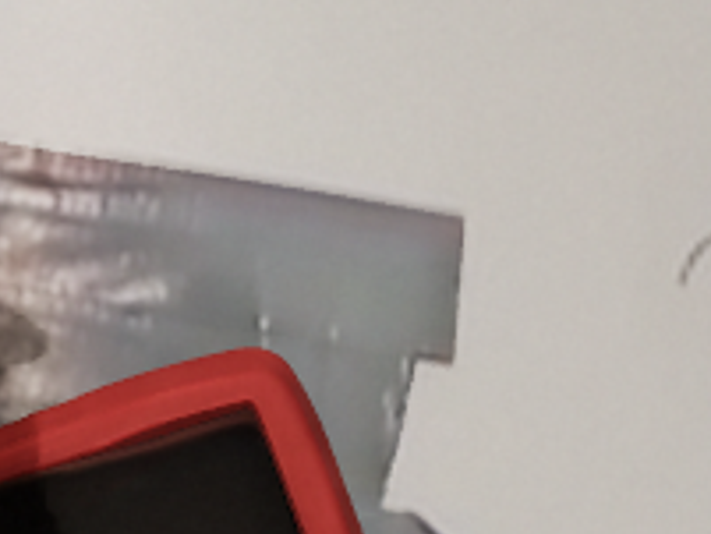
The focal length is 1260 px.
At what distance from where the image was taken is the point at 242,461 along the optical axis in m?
0.275

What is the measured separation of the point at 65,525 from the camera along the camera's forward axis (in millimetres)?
264

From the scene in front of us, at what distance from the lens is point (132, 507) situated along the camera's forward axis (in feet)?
0.879

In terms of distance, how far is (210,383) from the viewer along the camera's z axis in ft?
0.906

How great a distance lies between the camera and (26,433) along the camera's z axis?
269mm

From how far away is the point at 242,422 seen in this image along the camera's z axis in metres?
0.279

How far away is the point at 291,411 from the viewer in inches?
10.89

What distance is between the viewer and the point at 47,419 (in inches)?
10.72

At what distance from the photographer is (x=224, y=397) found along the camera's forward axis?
0.275 m
